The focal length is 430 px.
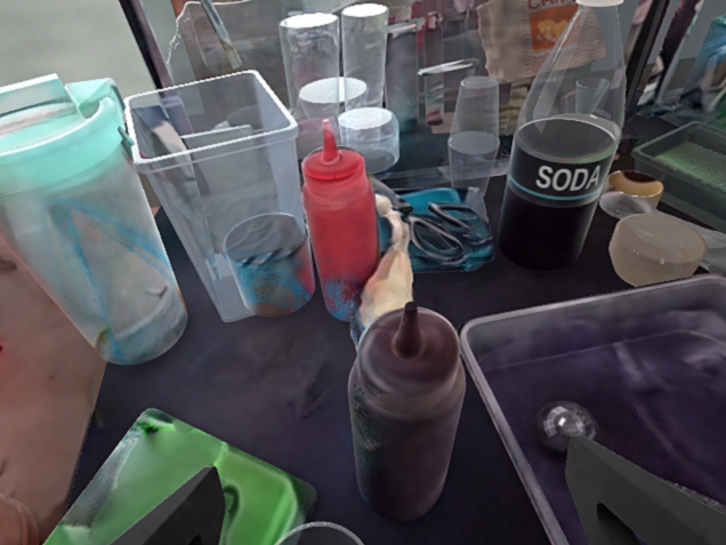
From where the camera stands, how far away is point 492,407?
0.976 ft

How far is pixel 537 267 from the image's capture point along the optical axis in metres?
0.46

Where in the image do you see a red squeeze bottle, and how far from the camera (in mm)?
[340, 239], 365 mm

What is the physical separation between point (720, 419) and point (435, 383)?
250 millimetres

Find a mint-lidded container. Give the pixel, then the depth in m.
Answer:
[73,261], 0.329 m

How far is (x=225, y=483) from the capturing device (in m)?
0.33

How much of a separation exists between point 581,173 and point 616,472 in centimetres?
35.2

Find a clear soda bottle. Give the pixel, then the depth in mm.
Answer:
(571, 178), 384 mm

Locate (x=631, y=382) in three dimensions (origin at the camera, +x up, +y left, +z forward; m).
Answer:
(-0.092, -0.225, 0.359)

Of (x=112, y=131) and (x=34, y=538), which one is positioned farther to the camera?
(x=34, y=538)

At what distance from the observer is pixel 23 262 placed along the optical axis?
0.33 meters

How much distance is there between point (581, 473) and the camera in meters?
0.10

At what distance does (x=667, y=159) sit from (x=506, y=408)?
0.43 m

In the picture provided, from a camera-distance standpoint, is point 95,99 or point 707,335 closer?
point 95,99

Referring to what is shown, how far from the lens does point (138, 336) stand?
0.40 meters

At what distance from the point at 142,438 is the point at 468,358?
10.98 inches

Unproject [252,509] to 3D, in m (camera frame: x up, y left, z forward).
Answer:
(-0.173, 0.080, 0.312)

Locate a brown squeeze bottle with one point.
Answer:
(424, 402)

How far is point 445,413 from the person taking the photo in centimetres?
22.2

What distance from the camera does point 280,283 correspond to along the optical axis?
419 mm

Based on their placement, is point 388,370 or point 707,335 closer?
point 388,370
